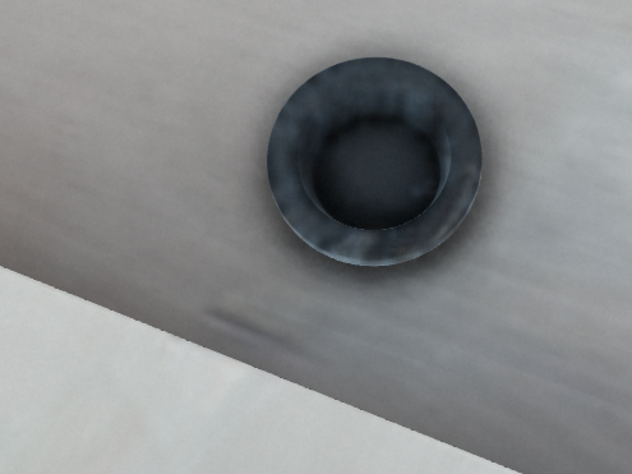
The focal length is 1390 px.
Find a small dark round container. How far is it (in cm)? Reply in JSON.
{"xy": [364, 133], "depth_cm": 27.3}
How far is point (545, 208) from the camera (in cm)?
27.0
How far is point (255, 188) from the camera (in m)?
0.274
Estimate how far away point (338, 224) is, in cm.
25.5
